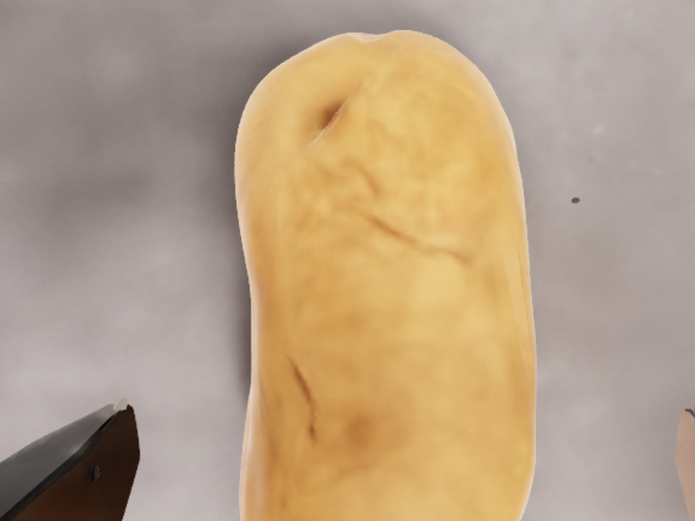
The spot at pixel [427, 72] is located 56 mm from the end effector's fingertips.
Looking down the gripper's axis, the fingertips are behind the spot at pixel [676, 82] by 76 mm.
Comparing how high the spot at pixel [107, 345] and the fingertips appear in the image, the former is higher.
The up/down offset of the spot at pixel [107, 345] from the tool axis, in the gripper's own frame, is 14 mm down.
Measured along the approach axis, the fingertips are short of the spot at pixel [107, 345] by 52 mm.
